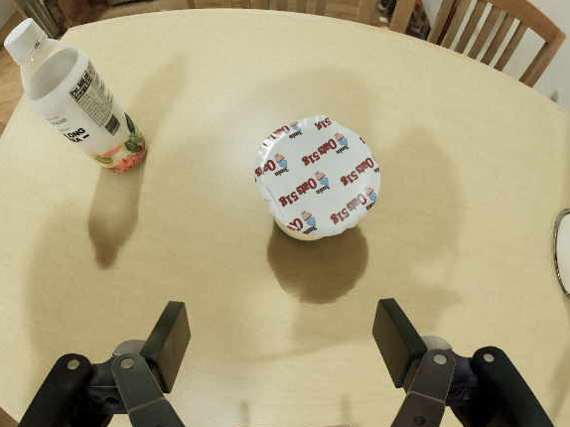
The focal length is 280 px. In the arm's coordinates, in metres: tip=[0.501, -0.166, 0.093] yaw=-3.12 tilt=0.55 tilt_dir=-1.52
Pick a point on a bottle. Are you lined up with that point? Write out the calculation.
Bottle: at (75, 91)
Spot straight below the gripper: (279, 297)
Error right in the picture ≈ -0.163 m
Error up in the picture ≈ 0.146 m
Picture right, in the arm's axes = (cos(yaw), sin(yaw)) = (cos(-3.12), sin(-3.12)) = (-1.000, -0.022)
Picture up, in the arm's axes = (-sin(yaw), cos(yaw)) = (0.022, -1.000)
Move = error right × picture right + error up × picture up = -0.163 × (-1.000, -0.022) + 0.146 × (0.022, -1.000) = (0.166, -0.142) m
Target = tip + move = (0.501, -0.166) + (0.166, -0.142) = (0.667, -0.308) m
Length of the move = √(0.166² + (-0.142)²) = 0.218 m
Lined up (within 0.02 m)? 0.218 ≥ 0.02, so no
